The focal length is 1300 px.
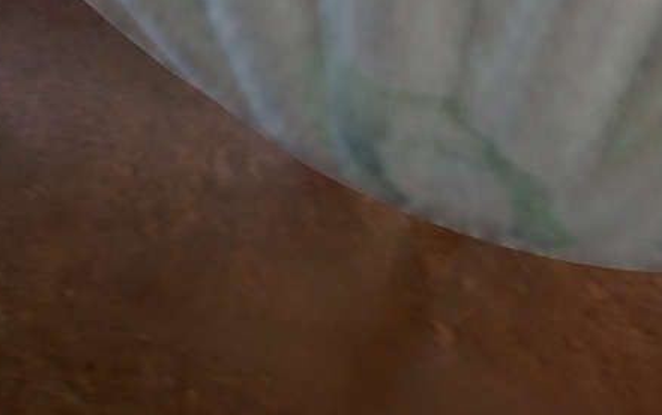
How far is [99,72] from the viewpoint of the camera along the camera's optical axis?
0.289m

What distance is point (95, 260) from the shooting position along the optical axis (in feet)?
0.714

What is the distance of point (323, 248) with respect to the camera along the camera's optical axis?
9.73 inches

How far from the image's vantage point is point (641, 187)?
117 mm

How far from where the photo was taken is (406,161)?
0.122 m

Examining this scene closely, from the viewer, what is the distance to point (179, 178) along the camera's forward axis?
25.5cm

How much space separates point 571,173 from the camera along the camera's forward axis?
0.118 meters

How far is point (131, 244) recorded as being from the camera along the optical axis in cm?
22.6

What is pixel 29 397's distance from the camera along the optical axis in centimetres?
18.0

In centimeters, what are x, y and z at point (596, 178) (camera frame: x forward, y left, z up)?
(11.7, -2.4, 0.3)

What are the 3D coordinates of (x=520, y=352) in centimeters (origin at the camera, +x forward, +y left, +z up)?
(23.5, -3.4, -2.6)
